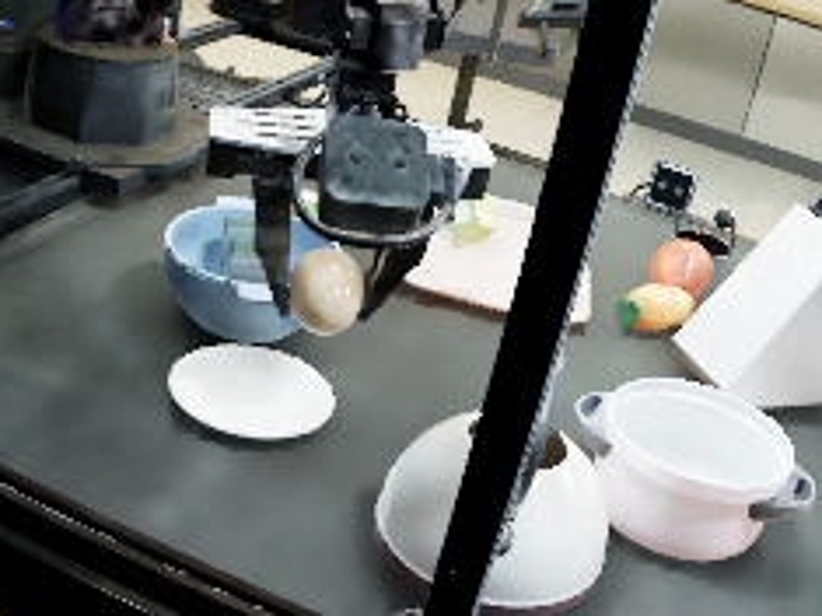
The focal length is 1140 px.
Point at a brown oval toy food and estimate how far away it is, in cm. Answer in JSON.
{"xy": [316, 292], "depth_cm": 61.5}
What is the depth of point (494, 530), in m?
0.420
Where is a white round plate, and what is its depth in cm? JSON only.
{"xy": [232, 400], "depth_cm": 66.6}
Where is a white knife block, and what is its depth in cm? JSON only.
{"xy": [788, 351], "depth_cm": 76.2}
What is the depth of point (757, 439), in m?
0.651
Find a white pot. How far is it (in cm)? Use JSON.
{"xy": [645, 446], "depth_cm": 68.7}
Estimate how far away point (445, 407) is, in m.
0.711
